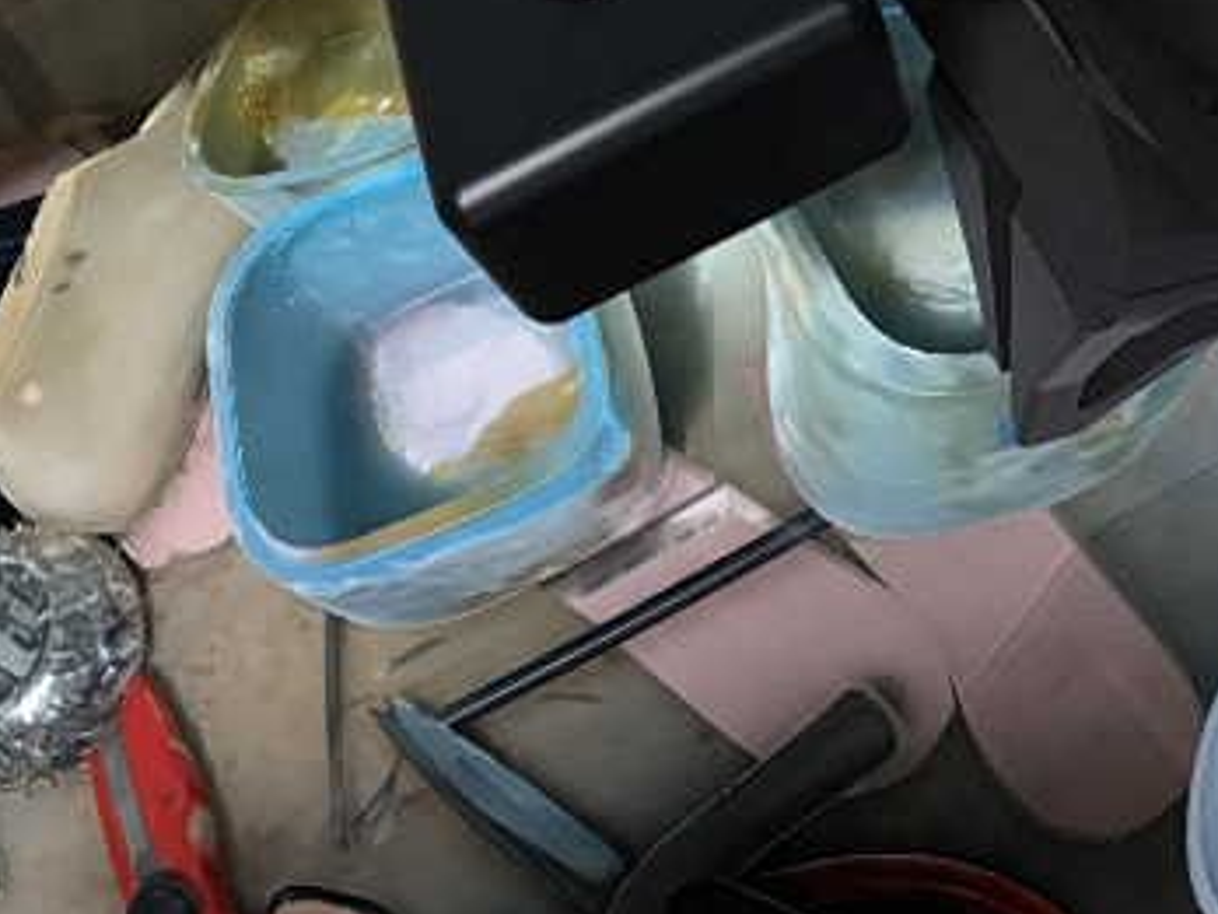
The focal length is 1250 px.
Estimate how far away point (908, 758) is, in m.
0.290
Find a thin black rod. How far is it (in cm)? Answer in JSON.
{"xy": [701, 586], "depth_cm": 31.5}
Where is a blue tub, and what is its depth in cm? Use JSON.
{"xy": [341, 369], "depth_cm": 37.3}
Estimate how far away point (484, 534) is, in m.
0.270
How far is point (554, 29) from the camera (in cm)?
10.7
